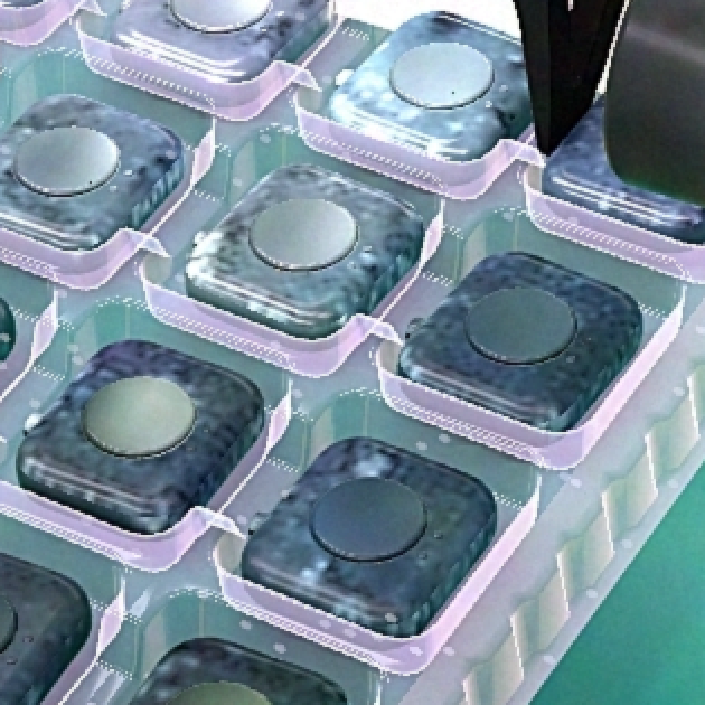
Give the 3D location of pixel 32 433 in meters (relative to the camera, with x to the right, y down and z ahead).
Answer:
(-0.063, 0.016, 0.776)

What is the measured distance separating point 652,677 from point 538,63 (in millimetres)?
145

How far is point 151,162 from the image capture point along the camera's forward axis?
2.732 feet

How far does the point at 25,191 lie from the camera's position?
2.714ft

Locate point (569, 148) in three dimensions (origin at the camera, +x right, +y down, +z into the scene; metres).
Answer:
(0.046, -0.043, 0.829)

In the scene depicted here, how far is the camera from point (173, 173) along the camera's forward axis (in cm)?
83.6

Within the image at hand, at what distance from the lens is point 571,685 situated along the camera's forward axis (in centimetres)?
73.8

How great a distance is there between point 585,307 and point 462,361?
29 mm

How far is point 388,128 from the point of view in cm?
83.7

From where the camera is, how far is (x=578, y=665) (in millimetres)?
741

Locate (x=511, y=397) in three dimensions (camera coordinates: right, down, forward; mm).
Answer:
(31, 9, 776)

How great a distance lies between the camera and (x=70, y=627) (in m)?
0.739

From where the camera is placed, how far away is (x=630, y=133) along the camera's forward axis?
0.519 metres

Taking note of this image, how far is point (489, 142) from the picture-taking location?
83.5 centimetres
